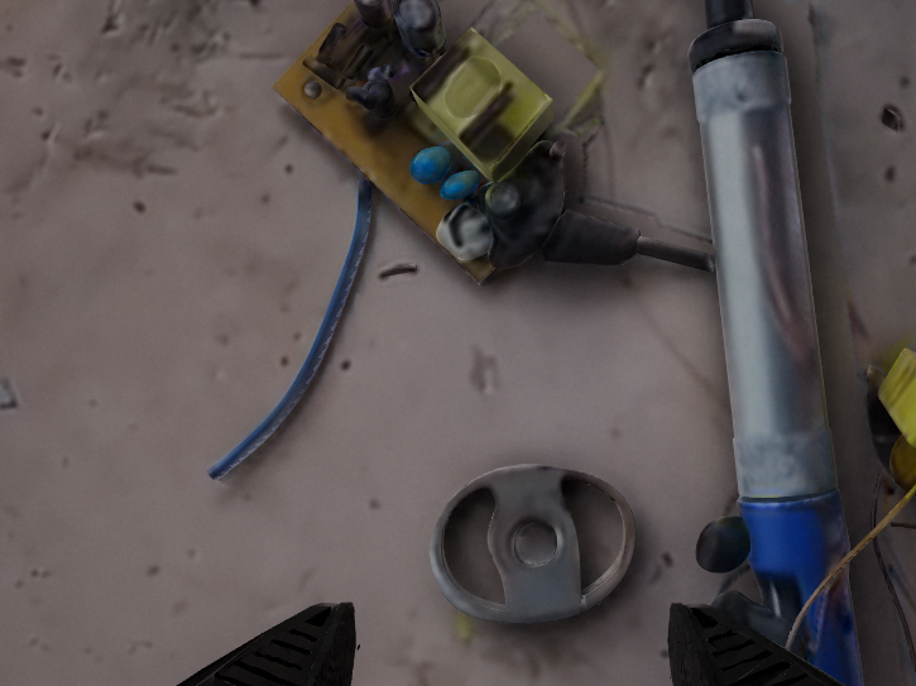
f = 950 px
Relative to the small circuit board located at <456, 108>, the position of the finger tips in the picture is lower.
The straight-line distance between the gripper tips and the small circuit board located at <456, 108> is 0.091 m.
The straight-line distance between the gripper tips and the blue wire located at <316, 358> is 0.070 m.
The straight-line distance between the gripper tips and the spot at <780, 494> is 0.056 m.
